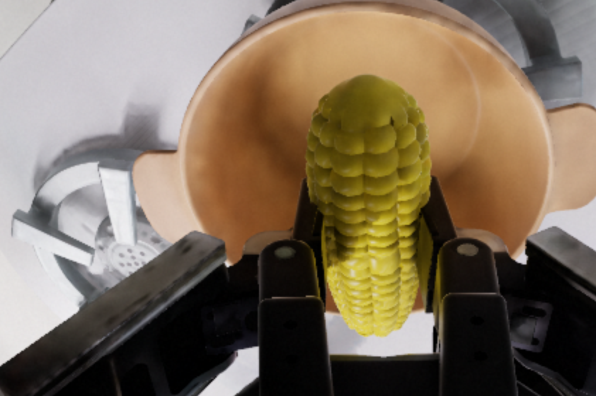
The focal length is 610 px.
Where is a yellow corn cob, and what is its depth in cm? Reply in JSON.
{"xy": [367, 115], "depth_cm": 13.5}
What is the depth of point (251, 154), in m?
0.231
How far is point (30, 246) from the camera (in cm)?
32.1
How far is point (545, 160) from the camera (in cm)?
18.3
